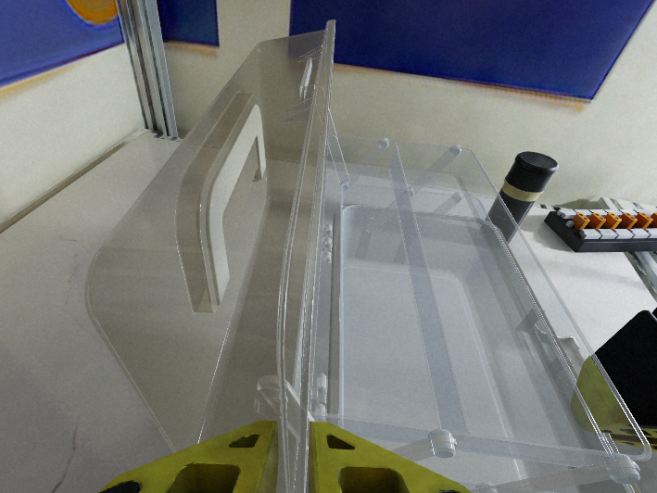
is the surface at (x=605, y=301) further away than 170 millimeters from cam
yes
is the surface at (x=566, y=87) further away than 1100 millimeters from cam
no
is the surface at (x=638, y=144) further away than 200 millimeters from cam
yes
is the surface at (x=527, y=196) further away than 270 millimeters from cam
yes
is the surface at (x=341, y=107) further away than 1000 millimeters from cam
no
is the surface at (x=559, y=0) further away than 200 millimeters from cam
yes
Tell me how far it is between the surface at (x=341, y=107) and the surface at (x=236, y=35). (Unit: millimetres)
190
